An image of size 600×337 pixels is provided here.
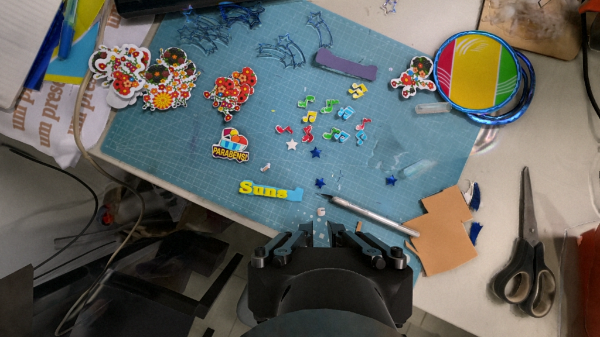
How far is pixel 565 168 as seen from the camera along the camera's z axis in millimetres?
280

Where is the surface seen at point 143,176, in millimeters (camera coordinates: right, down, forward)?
(-208, 10, 275)

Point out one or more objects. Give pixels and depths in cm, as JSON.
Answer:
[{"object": "silver craft knife", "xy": [385, 220], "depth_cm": 26.5}, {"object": "tan sheet", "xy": [436, 231], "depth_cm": 27.0}, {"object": "blue name board", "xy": [290, 195], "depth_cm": 27.1}]

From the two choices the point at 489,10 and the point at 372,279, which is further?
the point at 489,10

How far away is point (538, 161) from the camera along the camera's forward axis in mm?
280

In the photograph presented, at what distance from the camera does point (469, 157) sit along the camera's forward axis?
27.9 centimetres

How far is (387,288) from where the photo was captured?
101 mm

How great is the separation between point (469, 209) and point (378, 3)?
1.001 feet

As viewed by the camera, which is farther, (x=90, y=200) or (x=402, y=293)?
(x=90, y=200)

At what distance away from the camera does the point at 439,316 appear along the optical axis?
274mm

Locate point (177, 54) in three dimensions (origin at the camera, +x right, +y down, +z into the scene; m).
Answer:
(-0.161, -0.150, 0.272)

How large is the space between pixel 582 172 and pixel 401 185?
248 millimetres

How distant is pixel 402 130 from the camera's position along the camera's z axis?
27.7 cm

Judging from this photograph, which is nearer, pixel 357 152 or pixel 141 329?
pixel 357 152

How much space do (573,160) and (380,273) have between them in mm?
375

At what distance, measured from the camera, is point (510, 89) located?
0.893 feet

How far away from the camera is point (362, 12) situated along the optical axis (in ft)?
0.927

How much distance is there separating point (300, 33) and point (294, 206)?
23.3 centimetres
